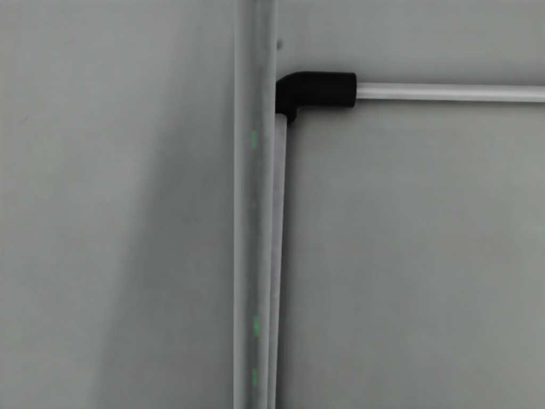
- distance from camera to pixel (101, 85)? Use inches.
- 6.6 inches
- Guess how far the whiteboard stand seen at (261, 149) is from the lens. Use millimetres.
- 58 millimetres
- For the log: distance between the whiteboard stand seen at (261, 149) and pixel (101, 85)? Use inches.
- 4.9 inches
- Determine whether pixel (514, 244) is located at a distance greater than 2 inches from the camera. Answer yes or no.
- yes
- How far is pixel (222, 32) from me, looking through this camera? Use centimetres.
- 17.3 centimetres
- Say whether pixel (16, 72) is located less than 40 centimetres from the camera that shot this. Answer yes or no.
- yes
